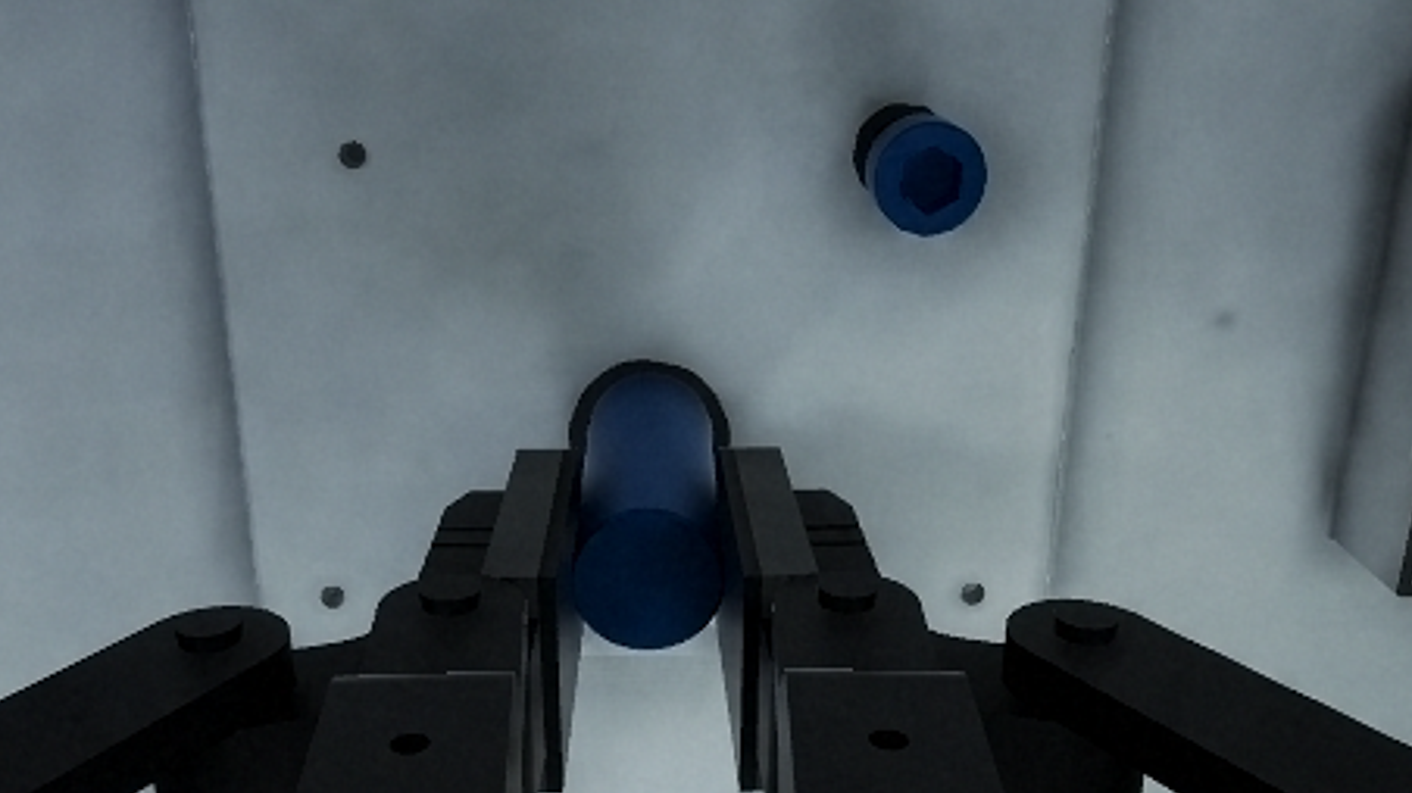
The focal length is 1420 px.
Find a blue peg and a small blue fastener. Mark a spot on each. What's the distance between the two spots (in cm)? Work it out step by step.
Blue peg: at (666, 597), depth ≈ 14.6 cm
Small blue fastener: at (926, 185), depth ≈ 16.6 cm
Offset in the image plane ≈ 5.6 cm
Depth offset = 16.6 - 14.6 = 2.0 cm
Straight-line distance = √(offset in the image plane² + depth offset²) = √(5.6² + 2.0²) = 5.9 cm
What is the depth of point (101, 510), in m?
0.204
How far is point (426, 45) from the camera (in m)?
0.173
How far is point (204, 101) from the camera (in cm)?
17.5
